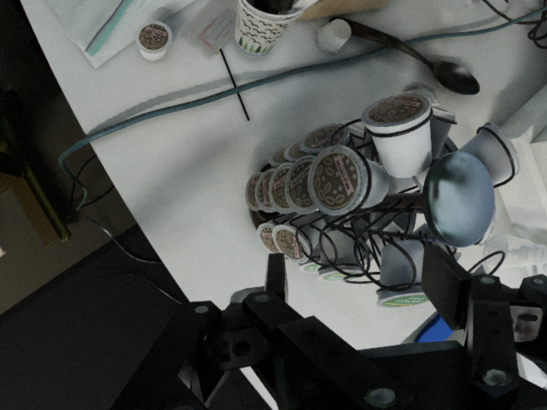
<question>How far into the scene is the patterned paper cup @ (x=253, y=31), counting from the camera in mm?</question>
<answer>460</answer>
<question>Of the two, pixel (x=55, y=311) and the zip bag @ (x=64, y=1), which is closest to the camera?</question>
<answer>zip bag @ (x=64, y=1)</answer>
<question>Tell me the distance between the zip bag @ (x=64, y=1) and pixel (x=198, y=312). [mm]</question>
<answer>553</answer>
